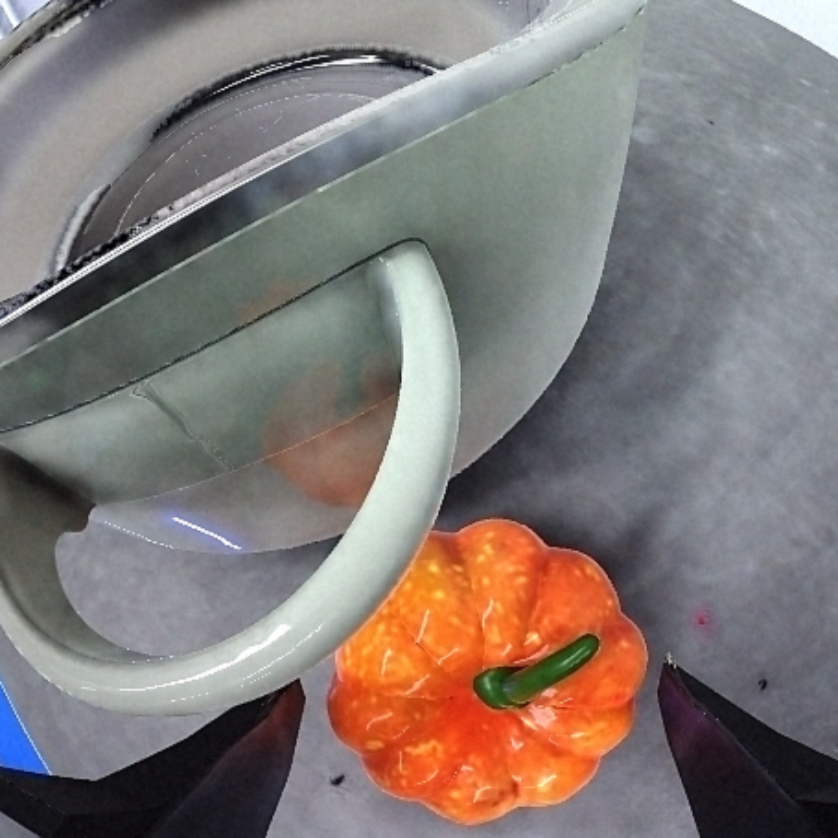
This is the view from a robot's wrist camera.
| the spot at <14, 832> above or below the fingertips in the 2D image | Below. |
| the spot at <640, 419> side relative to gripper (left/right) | Right. |
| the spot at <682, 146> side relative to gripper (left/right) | Right. |
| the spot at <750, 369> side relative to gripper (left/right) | Right. |
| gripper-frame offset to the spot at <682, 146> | Right by 4.5 inches, up by 7.3 inches and forward by 6.3 inches. |
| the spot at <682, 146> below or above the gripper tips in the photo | Above. |
